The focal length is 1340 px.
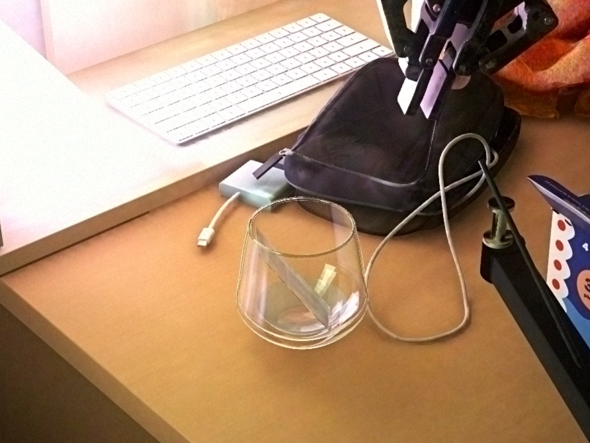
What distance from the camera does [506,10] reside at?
868 millimetres

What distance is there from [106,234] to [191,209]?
0.258 ft

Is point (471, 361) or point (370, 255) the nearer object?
point (471, 361)

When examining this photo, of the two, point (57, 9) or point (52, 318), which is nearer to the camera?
point (52, 318)

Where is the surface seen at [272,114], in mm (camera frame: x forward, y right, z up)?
(1260, -21, 100)

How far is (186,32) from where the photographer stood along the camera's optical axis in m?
1.413

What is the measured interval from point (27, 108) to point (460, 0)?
1.330ft

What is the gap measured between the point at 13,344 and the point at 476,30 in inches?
20.41

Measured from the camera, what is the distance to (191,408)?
37.08 inches

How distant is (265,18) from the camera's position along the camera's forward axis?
144.3cm

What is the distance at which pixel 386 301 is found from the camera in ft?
3.429

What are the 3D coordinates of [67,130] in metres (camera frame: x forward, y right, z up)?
(1.099, -0.186, 0.075)

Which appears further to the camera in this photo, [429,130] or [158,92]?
[158,92]

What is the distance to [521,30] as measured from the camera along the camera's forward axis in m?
0.881

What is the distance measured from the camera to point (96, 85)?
131.4cm

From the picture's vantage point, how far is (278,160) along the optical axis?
116.1cm

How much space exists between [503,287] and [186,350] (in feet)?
0.958
